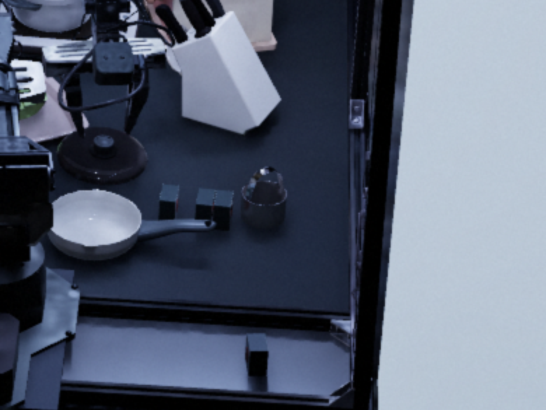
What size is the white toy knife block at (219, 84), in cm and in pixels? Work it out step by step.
Actual span ≈ 15.0 cm
Edges: (189, 29), (246, 133)
Span in pixels = √((246 - 189)² + (133 - 29)²) = 119 px
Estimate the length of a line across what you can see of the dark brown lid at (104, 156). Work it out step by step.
Actual span ≈ 11.3 cm
Edges: (56, 156), (146, 156)
Span in pixels = 146 - 56 = 90 px
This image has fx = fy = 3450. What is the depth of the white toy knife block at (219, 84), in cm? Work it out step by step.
Distance = focal length × actual span / span in pixels = 3450 × 15.0 / 119 = 434.9 cm
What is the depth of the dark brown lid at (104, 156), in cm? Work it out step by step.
Distance = focal length × actual span / span in pixels = 3450 × 11.3 / 90 = 433.2 cm
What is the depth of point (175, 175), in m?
4.30
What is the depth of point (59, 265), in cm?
413.7
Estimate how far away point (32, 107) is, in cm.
439.7
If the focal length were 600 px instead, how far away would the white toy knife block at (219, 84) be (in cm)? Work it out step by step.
Distance = focal length × actual span / span in pixels = 600 × 15.0 / 119 = 75.6 cm
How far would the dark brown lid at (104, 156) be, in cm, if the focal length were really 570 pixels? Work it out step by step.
Distance = focal length × actual span / span in pixels = 570 × 11.3 / 90 = 71.6 cm
